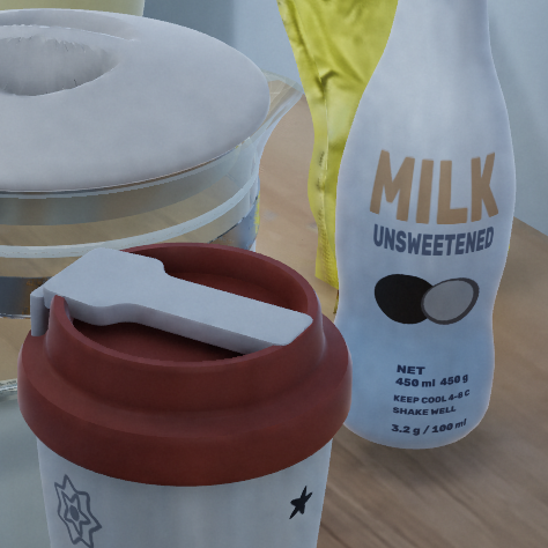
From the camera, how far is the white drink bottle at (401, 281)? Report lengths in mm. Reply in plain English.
In this image, the depth of the white drink bottle at (401, 281) is roughly 672 mm.

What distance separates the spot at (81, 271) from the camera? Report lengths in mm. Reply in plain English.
Seen from the camera, the spot at (81, 271) lies at a depth of 472 mm.

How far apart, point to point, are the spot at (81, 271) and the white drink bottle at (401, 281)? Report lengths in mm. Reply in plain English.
The vector from the spot at (81, 271) to the white drink bottle at (401, 281) has a length of 223 mm.

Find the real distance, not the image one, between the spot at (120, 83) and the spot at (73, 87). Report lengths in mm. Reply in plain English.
The 3D distance between the spot at (120, 83) and the spot at (73, 87) comes to 25 mm.

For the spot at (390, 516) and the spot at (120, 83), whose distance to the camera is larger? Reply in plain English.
Depth comparison of the spot at (390, 516) and the spot at (120, 83): the farther is the spot at (390, 516).

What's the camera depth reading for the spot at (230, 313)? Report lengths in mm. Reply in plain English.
The camera sees the spot at (230, 313) at a depth of 454 mm.

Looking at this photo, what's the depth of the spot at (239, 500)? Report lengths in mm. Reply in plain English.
By my estimate, the spot at (239, 500) is 445 mm from the camera.

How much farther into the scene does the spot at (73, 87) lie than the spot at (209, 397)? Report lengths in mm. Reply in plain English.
The additional distance from the camera to the spot at (73, 87), beyond the spot at (209, 397), is 155 mm.

